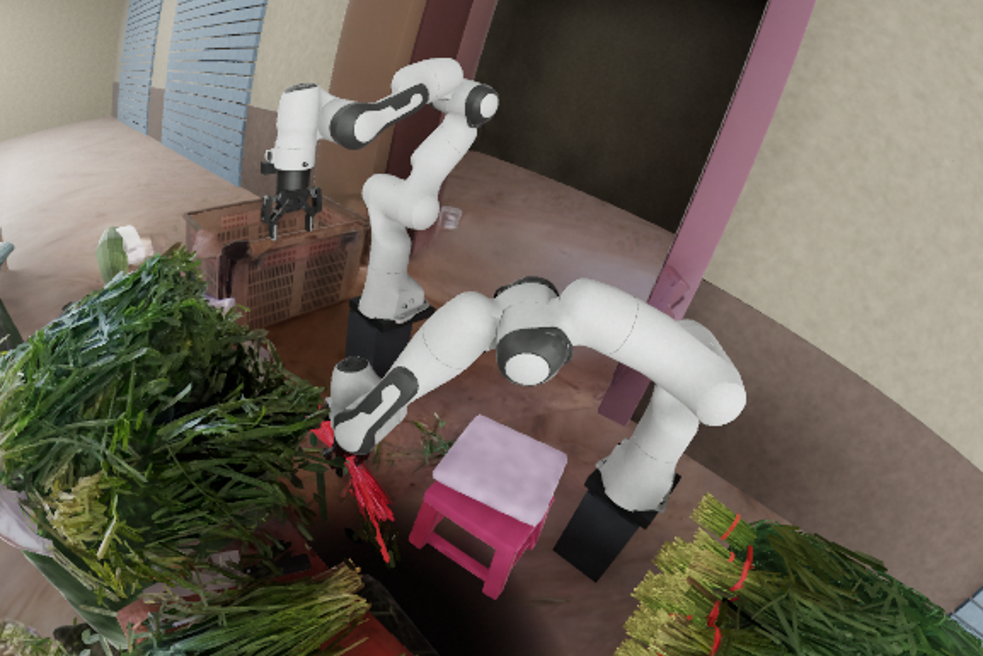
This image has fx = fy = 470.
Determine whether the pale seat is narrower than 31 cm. Yes.
